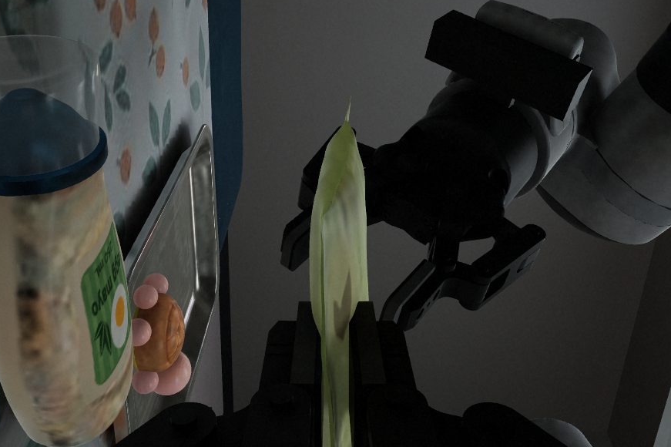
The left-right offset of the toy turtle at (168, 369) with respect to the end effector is 10.5 cm left.
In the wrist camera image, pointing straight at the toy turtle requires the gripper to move down.
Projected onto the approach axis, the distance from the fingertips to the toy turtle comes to 23.6 cm.
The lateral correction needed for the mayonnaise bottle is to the left.
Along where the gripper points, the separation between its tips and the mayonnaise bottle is 5.5 cm.
